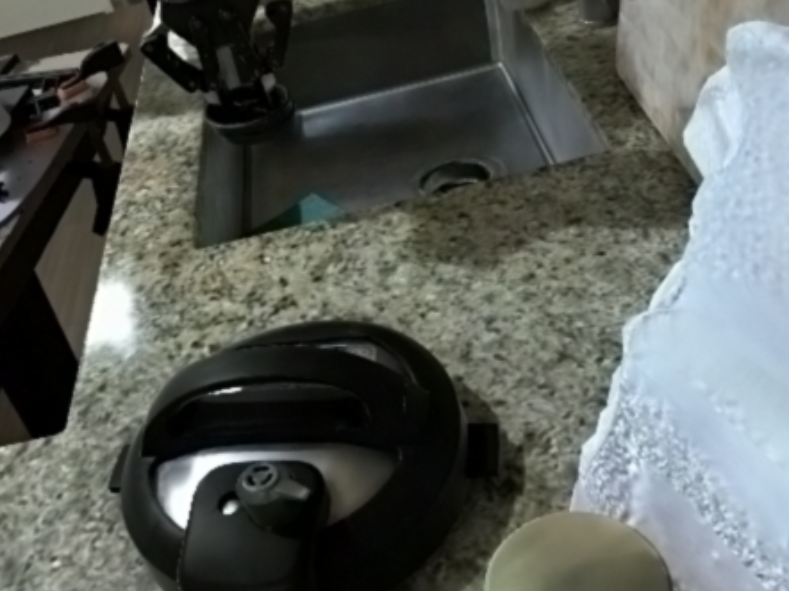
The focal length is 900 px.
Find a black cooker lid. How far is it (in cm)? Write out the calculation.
Pixel: (272, 427)
Opposite edges: (160, 587), (433, 355)
Size in the image = sqrt((433 - 160)**2 + (587 - 355)**2) = 358 px
Actual size ~ 21.9 cm
Depth = focal length * actual size / size in the image = 900 * 21.9 / 358 = 55.1 cm
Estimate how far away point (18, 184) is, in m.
1.084
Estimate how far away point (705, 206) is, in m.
0.379
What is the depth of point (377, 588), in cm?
50.4
